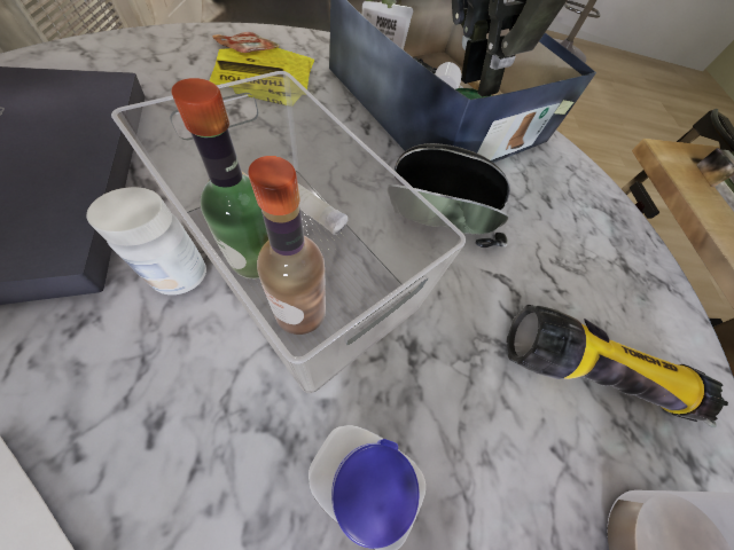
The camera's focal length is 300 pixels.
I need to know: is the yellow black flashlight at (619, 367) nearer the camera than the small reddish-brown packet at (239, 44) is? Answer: Yep
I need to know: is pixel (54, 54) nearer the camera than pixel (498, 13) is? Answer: Nope
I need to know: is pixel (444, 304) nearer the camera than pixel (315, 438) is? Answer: Nope
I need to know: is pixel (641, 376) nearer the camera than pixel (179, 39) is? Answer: Yep
